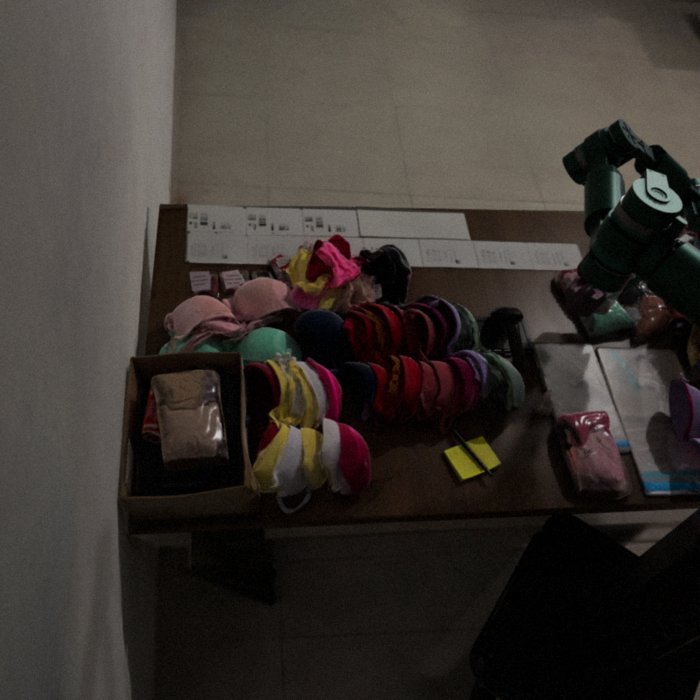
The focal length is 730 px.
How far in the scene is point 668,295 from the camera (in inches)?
39.77

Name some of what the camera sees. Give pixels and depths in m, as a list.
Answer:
- beige bagged garment [185,394]: 1.399 m

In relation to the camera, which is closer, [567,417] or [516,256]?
[567,417]

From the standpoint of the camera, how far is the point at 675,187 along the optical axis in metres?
1.39

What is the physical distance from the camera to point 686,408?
1.68m

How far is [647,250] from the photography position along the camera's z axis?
101.4 centimetres

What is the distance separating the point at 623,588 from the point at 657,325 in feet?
2.21

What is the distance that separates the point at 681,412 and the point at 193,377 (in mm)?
1106

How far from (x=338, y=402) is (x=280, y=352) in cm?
16.9

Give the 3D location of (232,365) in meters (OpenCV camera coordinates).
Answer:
(-0.246, 0.032, 1.520)

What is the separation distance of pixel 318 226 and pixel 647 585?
1.14 m

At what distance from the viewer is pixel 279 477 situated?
138.0 centimetres

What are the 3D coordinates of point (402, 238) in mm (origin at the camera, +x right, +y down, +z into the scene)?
(139, -297, 1936)

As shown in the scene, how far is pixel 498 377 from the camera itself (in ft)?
5.57

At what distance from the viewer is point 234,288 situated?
1756 millimetres

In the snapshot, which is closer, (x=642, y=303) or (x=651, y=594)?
(x=651, y=594)

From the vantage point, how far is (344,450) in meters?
1.42

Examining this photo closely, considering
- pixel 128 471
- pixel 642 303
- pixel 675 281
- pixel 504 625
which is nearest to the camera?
pixel 675 281
